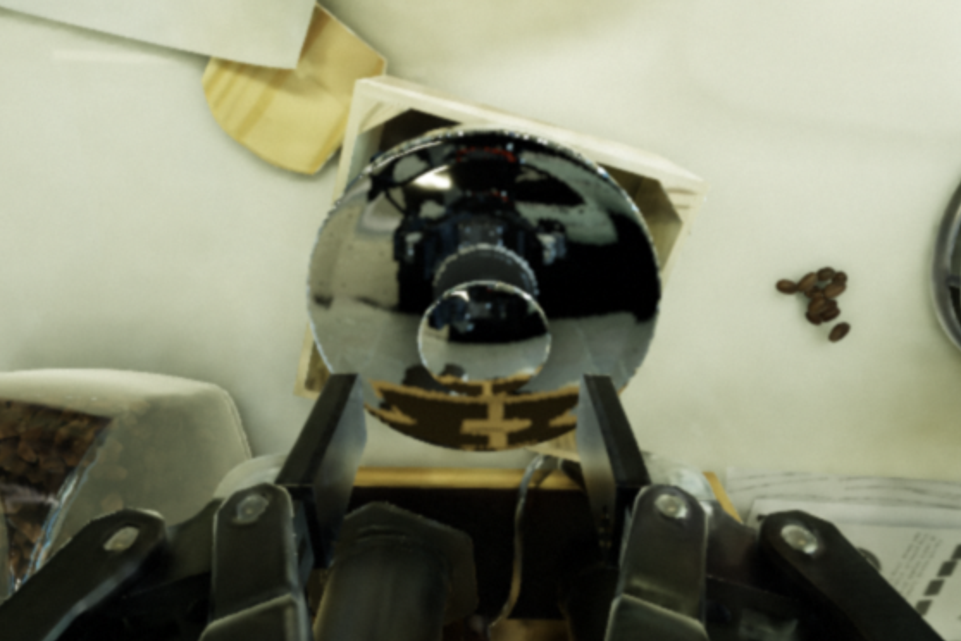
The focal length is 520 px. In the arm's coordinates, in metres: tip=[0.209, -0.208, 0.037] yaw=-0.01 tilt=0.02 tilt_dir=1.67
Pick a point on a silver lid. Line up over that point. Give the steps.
Silver lid: at (510, 240)
Spot straight below the gripper: (473, 343)
Error right in the picture ≈ 0.012 m
Error up in the picture ≈ 0.025 m
Picture right, in the arm's axes = (cos(yaw), sin(yaw)) = (cos(-0.01), sin(-0.01)) = (1.000, -0.010)
Picture up, in the arm's axes = (-sin(yaw), cos(yaw)) = (0.010, 1.000)
Move = error right × picture right + error up × picture up = 0.012 × (1.000, -0.010) + 0.025 × (0.010, 1.000) = (0.012, 0.025) m
Target = tip + move = (0.209, -0.208) + (0.012, 0.025) = (0.221, -0.183) m
Length of the move = √(0.012² + 0.025²) = 0.028 m
Already lined up (within 0.02 m)? 0.028 ≥ 0.02, so no
